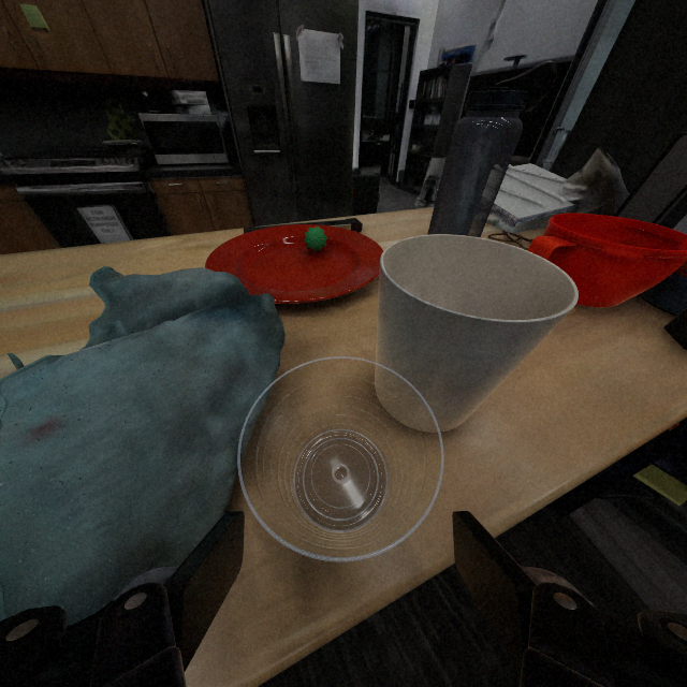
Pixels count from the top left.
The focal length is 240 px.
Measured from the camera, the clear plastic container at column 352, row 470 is 0.162 m away.
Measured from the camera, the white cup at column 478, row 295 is 0.181 m away.
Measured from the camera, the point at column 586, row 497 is 0.821 m away.
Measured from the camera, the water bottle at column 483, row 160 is 0.334 m away.
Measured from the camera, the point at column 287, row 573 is 0.128 m away.
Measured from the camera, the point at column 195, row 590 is 0.067 m away.
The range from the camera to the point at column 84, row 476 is 0.100 m.
